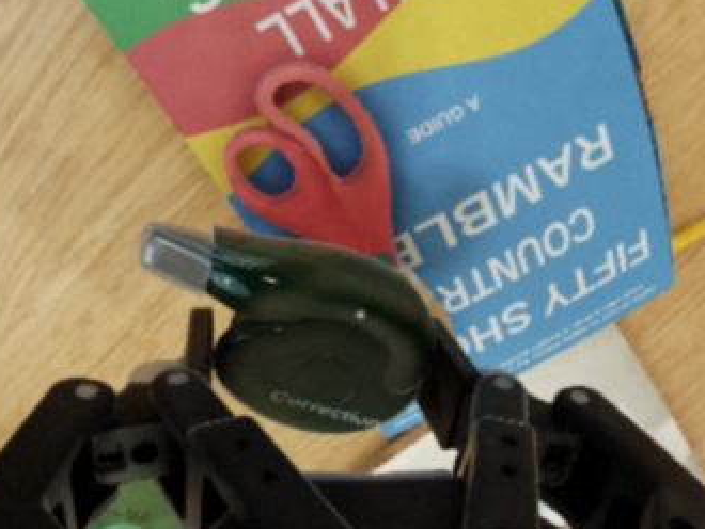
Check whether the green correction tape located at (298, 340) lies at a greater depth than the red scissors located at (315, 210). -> No
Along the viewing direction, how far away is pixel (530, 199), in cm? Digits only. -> 21.2
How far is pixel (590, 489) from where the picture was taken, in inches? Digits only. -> 5.0
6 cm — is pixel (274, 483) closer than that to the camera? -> No
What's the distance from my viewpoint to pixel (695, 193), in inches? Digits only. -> 10.5
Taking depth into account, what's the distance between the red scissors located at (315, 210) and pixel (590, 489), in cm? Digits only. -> 11.7
